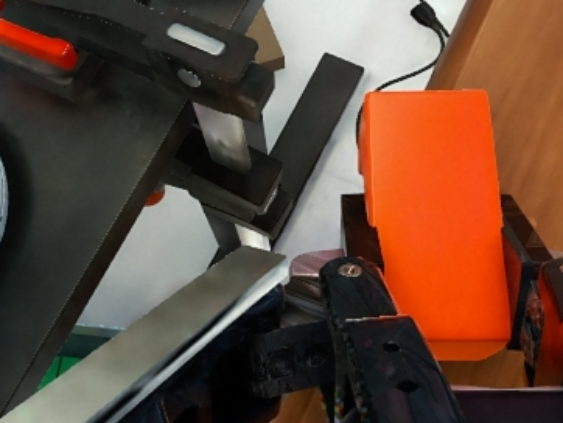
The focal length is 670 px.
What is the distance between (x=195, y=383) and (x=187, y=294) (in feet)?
0.048

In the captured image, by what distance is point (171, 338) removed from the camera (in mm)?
97

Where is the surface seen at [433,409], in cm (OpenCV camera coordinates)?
(1.9, 2.5, 8.2)

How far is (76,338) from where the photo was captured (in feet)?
3.055

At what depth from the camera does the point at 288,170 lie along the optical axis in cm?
95.2

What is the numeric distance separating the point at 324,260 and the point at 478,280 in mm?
33

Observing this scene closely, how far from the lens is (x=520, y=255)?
0.132 metres

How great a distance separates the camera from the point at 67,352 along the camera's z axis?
3.035 ft

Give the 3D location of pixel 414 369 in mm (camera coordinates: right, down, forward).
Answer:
(18, 21, 89)

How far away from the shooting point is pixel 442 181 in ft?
0.489

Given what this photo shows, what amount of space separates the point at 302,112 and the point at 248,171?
0.703 metres

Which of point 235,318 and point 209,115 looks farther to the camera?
point 209,115

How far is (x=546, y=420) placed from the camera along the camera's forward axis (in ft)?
0.291

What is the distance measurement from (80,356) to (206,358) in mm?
879

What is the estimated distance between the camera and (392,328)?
0.098 meters

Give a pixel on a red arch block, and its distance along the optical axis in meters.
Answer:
[450, 283], 0.140 meters
